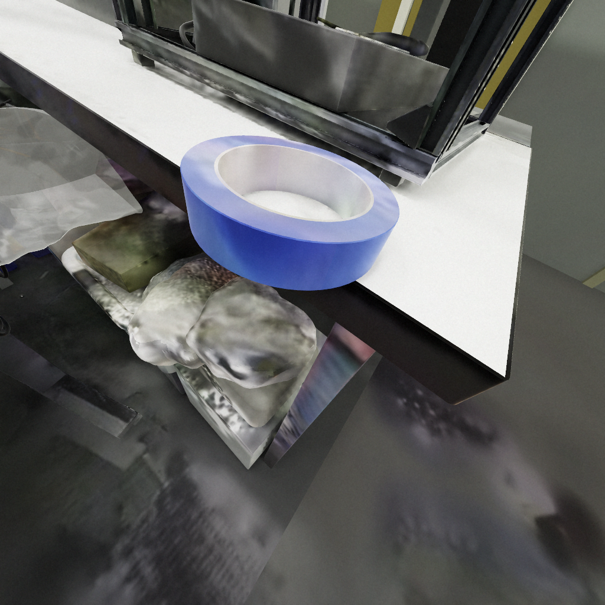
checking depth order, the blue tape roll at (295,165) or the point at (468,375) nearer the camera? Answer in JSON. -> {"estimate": "point at (468,375)"}
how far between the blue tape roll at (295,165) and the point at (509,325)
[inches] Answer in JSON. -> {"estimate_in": 5.7}
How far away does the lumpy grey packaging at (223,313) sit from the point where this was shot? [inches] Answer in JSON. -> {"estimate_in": 14.5}
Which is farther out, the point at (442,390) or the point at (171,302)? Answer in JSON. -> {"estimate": "point at (171,302)"}
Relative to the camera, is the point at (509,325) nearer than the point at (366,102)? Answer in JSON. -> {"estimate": true}
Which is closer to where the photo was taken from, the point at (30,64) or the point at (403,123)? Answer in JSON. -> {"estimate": "point at (403,123)"}
